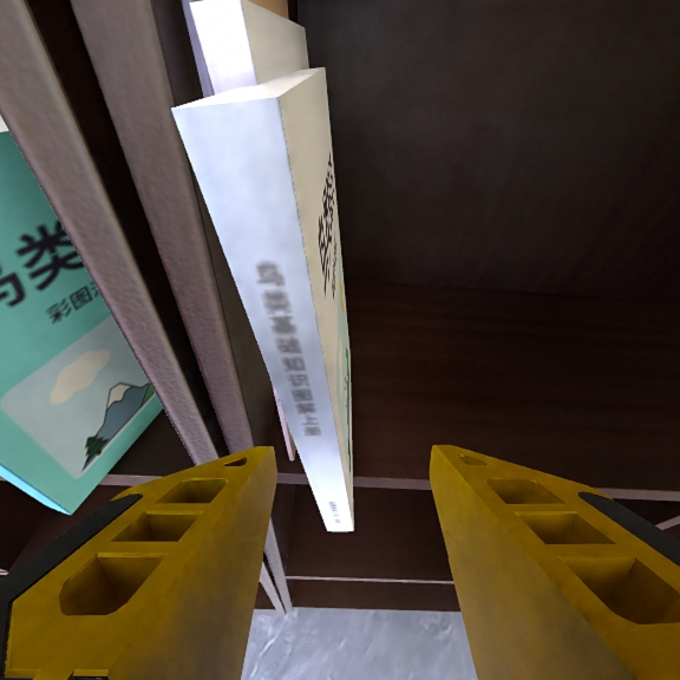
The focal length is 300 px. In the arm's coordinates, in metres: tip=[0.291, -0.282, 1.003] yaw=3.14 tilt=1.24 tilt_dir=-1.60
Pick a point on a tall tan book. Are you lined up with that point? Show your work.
Tall tan book: at (204, 77)
Spot straight below the gripper: (315, 636)
Error right in the image ~ -0.046 m
Error up in the image ~ 0.067 m
Image right, in the arm's axes = (cos(yaw), sin(yaw)) = (cos(3.14), sin(3.14)) = (-1.000, 0.002)
Image up, in the arm's axes = (-sin(yaw), cos(yaw)) = (-0.002, -1.000)
Move = error right * image right + error up * image up = -0.046 * (-1.000, 0.002) + 0.067 * (-0.002, -1.000) = (0.046, -0.067) m
Target = tip + move = (0.291, -0.282) + (0.046, -0.067) = (0.337, -0.349) m
Distance to move = sqrt(0.046**2 + (-0.067)**2) = 0.081 m
Lined up (within 0.02 m)? 0.081 >= 0.02, so no
